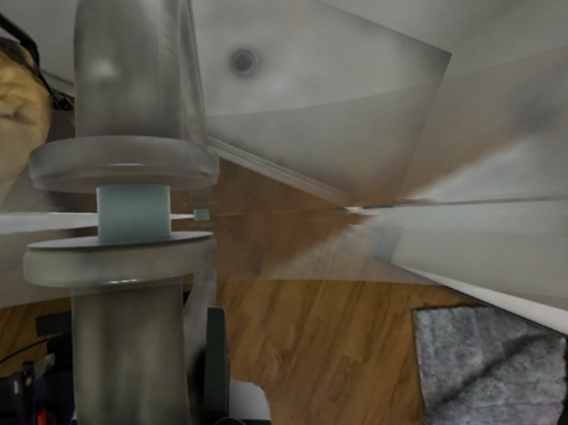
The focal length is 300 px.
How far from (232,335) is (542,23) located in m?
1.362

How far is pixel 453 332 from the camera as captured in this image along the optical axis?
1.366m

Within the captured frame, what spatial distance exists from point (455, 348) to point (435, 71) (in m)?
1.093

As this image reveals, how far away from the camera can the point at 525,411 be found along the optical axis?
1.359m

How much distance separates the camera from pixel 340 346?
50.07 inches

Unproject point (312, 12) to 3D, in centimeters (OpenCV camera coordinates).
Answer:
(7.2, -81.6, 125.3)

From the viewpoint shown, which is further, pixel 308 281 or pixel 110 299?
pixel 308 281

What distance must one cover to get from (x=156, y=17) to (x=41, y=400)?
55.6 centimetres

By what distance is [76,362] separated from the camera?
0.137ft

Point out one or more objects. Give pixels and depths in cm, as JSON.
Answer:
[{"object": "bath mat", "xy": [466, 358], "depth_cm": 137.9}]

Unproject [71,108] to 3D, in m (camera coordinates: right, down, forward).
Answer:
(-0.518, -0.246, 0.608)

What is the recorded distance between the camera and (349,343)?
128.0 centimetres

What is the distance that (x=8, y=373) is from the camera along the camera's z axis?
0.960 metres

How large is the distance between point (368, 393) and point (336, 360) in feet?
0.559

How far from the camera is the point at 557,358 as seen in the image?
136.6 centimetres

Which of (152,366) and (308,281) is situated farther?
(308,281)

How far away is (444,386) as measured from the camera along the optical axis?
4.451ft
